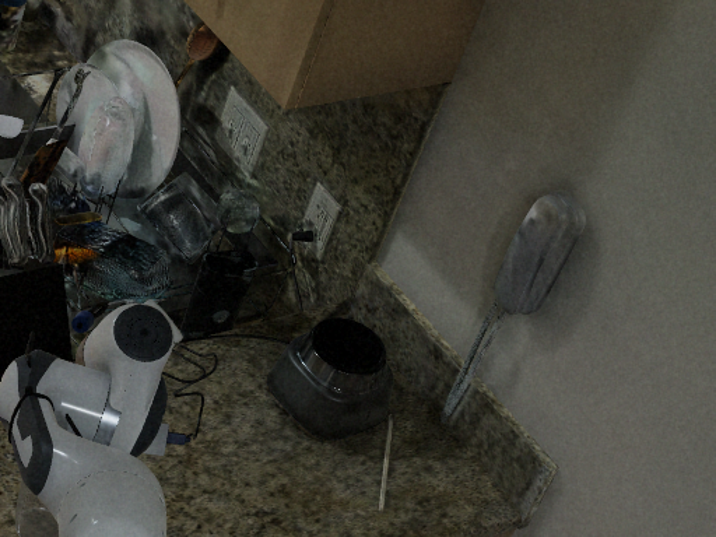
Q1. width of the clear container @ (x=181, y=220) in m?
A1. The clear container @ (x=181, y=220): about 0.12 meters.

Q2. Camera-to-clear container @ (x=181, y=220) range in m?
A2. The camera is 3.28 meters from the clear container @ (x=181, y=220).

